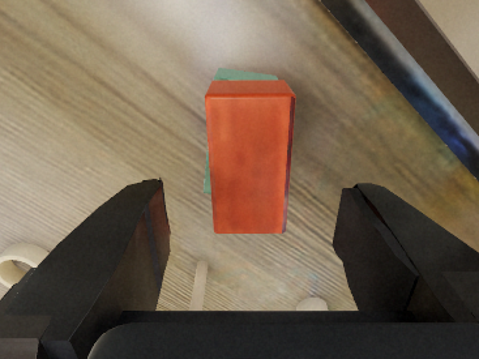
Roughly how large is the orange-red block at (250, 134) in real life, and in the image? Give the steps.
Actual span ≈ 6.3 cm
Edge pixels: (250, 79), (250, 233)
Apparent span = 233 − 79 = 154 px
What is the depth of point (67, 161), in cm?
20.0
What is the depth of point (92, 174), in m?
0.205
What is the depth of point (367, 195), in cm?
7.4
